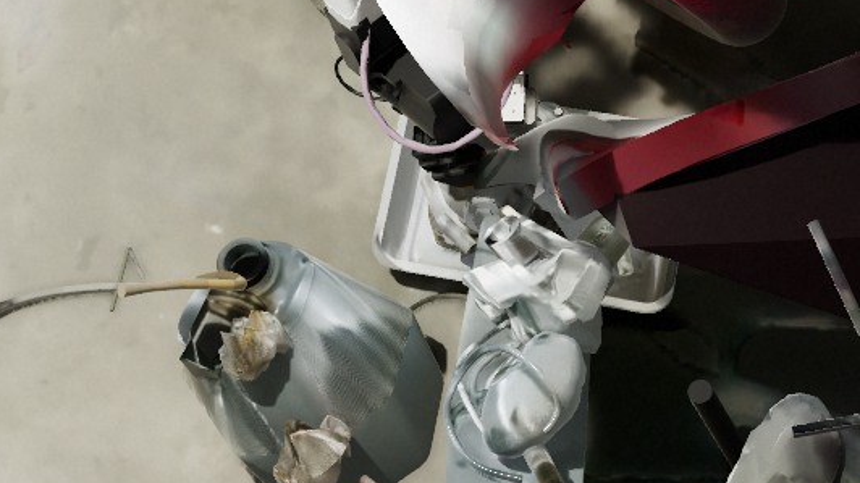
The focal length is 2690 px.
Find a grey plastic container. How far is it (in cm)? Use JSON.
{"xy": [322, 417], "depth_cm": 272.2}
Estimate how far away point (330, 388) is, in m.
2.725
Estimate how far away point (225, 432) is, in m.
2.748
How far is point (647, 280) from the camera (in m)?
2.881
